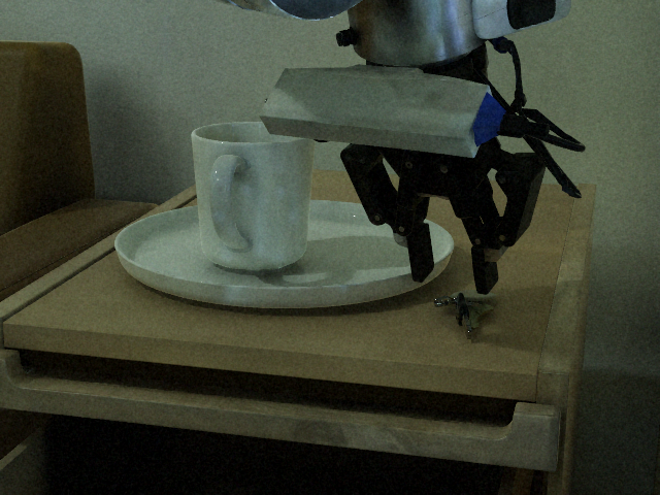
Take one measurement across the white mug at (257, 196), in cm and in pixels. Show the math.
True size ~ 8.5 cm
Edge pixels: (197, 196), (311, 196)
Size in the image = 311 - 197 = 114 px
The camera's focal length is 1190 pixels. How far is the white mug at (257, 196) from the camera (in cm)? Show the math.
Depth = focal length * true size / size in the image = 1190 * 8.5 / 114 = 88.7 cm
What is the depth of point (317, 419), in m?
0.743
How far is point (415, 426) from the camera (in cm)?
73.4
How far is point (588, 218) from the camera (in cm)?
108.4
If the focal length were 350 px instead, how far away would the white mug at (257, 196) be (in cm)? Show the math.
Depth = focal length * true size / size in the image = 350 * 8.5 / 114 = 26.1 cm
